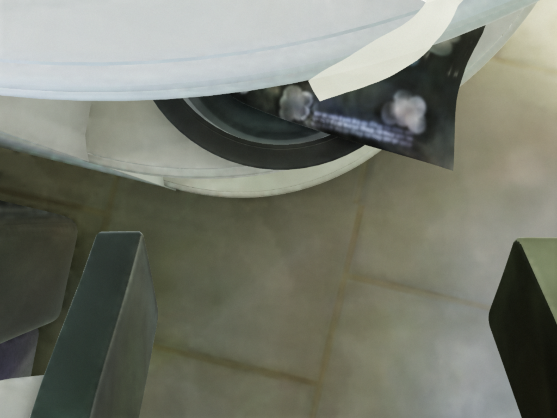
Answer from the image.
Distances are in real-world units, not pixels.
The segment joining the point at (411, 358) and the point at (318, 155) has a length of 480 millimeters.
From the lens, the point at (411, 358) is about 755 millimeters away.
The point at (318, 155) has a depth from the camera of 354 millimeters.
